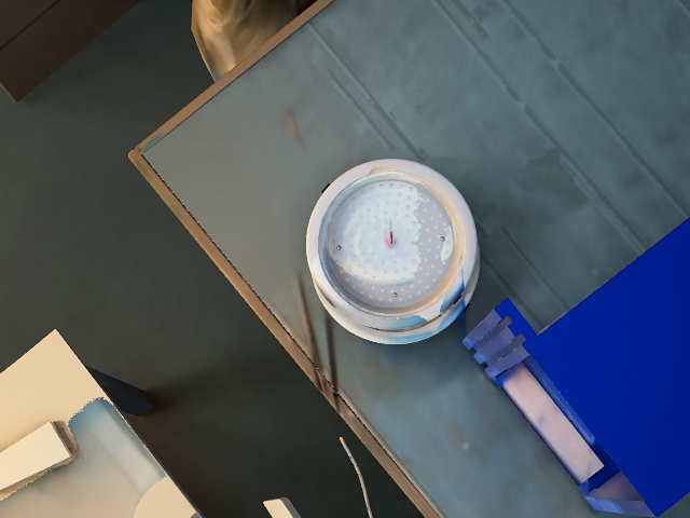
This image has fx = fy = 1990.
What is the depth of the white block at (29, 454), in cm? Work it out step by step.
Real size ≈ 4.0 cm
Endpoints: (22, 438), (38, 472)
Apparent size = √((38 - 22)² + (472 - 438)²) = 38 px
Depth = focal length × real size / apparent size = 1990 × 4.0 / 38 = 209.5 cm
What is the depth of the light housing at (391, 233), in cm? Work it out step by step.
Real size ≈ 17.8 cm
Endpoints: (391, 158), (391, 329)
Apparent size = 329 - 158 = 171 px
Depth = focal length × real size / apparent size = 1990 × 17.8 / 171 = 207.1 cm
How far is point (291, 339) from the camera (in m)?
2.12
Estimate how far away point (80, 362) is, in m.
2.11
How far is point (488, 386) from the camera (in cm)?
211.4
